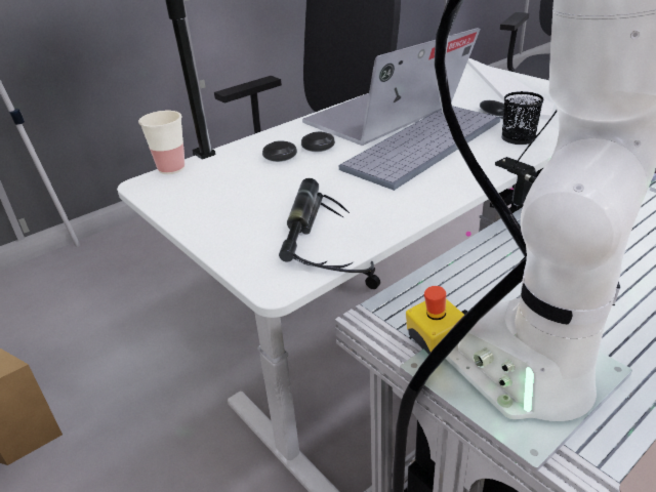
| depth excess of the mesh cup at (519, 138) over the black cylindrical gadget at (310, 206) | 0.26m. |
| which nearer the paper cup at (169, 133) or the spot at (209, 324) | The paper cup at (169, 133). |
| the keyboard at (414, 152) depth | 1.29m. |
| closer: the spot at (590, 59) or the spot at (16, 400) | The spot at (590, 59). |
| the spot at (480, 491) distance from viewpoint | 0.97m. |
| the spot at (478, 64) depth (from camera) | 1.79m. |
